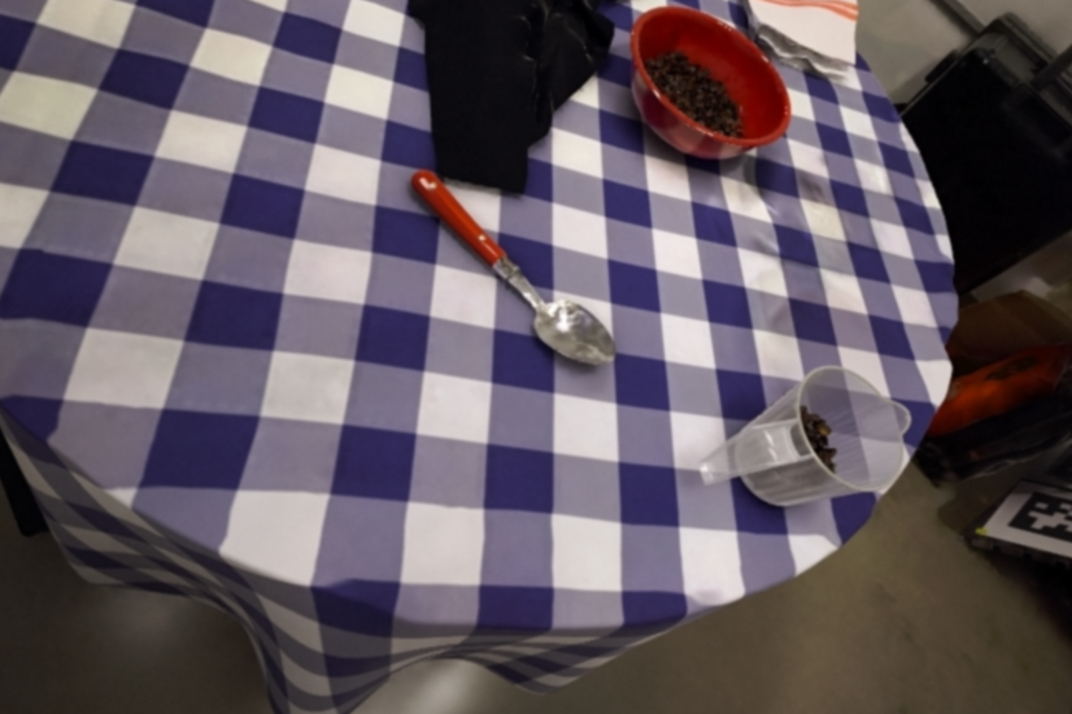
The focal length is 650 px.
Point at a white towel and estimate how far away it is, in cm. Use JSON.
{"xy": [802, 3], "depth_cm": 75.9}
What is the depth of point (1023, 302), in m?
1.474
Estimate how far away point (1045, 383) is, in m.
1.310
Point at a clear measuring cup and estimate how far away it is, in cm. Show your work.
Position in the image: (857, 407)
Endpoints: (771, 404), (844, 494)
Size in pixels = √((844 - 771)² + (494 - 404)²) = 116 px
True size ≈ 7.3 cm
Depth = focal length · true size / size in pixels = 650 · 7.3 / 116 = 40.9 cm
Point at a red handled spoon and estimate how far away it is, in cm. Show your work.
Position in the image: (591, 337)
Endpoints: (421, 198), (607, 363)
Size in pixels = √((607 - 421)² + (363 - 198)²) = 249 px
True size ≈ 17.6 cm
Depth = focal length · true size / size in pixels = 650 · 17.6 / 249 = 45.9 cm
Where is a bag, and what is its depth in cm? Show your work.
Position in the image: (957, 439)
Endpoints: (1000, 362), (1040, 453)
Size in pixels = √((1040 - 1000)² + (453 - 362)²) = 99 px
True size ≈ 21.8 cm
Depth = focal length · true size / size in pixels = 650 · 21.8 / 99 = 143.1 cm
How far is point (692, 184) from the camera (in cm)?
58.8
